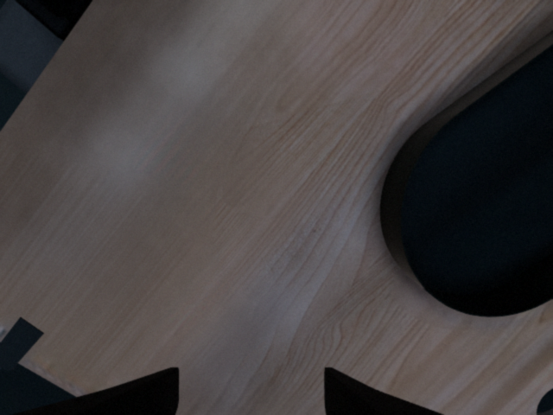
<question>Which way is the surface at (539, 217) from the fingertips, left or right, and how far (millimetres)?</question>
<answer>220 millimeters to the right</answer>
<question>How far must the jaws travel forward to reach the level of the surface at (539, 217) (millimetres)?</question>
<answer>roughly 111 millimeters</answer>
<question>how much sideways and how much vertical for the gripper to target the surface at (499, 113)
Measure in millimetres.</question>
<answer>174 millimeters to the right and 137 millimeters up</answer>
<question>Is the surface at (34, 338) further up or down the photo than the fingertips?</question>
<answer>up</answer>
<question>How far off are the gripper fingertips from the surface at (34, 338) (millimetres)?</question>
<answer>roughly 208 millimeters</answer>
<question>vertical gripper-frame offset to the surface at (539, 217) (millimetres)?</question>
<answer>61 millimeters up</answer>
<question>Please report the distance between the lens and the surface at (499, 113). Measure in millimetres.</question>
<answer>roughly 194 millimeters</answer>
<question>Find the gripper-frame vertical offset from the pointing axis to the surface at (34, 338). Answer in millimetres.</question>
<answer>32 millimeters down</answer>
